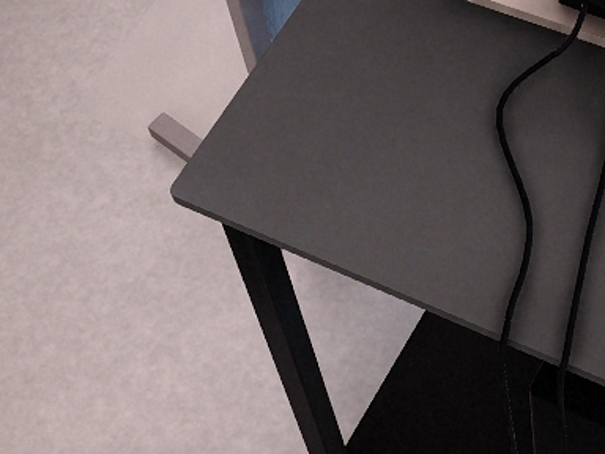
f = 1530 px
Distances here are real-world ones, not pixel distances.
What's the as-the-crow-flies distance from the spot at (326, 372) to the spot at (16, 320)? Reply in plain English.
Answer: The spot at (326, 372) and the spot at (16, 320) sit about 0.38 meters from each other.
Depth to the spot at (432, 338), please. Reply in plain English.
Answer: The z-distance from the camera to the spot at (432, 338) is 1.51 meters.
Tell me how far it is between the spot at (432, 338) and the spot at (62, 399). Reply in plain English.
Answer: A straight line from the spot at (432, 338) to the spot at (62, 399) would be 0.47 meters long.
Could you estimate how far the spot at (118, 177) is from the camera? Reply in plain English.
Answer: The spot at (118, 177) is at a depth of 1.90 meters.
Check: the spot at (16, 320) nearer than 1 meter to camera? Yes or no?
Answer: no
